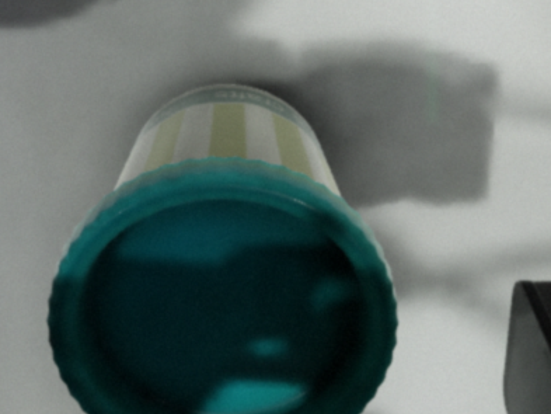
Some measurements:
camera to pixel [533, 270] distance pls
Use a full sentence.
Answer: The depth of pixel [533, 270] is 21.6 cm.
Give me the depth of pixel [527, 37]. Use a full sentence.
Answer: The distance between the lens and pixel [527, 37] is 19.4 cm.
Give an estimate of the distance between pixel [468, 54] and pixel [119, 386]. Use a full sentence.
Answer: In the real scene, pixel [468, 54] and pixel [119, 386] are separated by 8.7 cm, point to point.
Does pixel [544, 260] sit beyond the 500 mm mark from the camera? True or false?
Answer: false
